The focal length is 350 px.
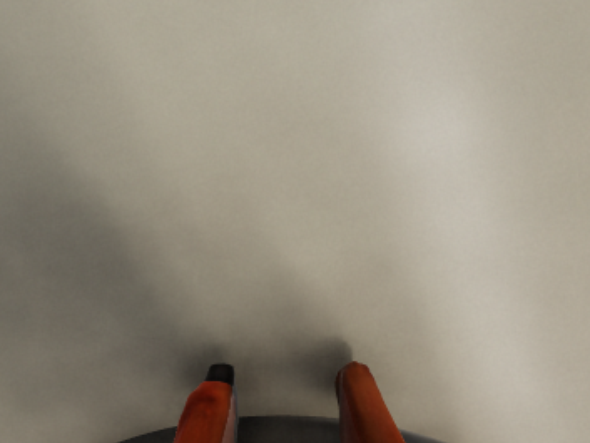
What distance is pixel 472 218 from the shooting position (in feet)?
0.31

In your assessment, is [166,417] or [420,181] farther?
[166,417]

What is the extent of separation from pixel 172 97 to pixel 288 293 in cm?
5.9

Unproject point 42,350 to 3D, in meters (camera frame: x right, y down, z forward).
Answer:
(-0.073, 0.035, 0.104)

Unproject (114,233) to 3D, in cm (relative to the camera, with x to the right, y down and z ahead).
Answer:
(-4.7, 0.2, 9.0)

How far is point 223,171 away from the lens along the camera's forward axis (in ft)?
0.28

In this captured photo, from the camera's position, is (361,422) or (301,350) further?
(301,350)

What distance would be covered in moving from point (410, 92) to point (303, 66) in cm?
2.6

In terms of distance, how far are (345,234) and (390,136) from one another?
0.03 metres

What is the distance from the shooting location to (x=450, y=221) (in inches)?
3.70

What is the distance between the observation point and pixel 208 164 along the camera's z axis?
0.276 feet

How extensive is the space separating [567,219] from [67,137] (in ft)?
0.41

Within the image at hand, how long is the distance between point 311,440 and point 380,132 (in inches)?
3.60

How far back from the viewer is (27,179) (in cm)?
8.3

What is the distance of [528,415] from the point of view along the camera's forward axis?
12.3cm

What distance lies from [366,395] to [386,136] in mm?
61

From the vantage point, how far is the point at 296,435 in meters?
0.12

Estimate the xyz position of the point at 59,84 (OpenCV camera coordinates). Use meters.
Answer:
(-0.055, -0.032, 0.074)

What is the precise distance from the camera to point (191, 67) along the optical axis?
0.244 feet

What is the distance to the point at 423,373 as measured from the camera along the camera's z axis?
114mm
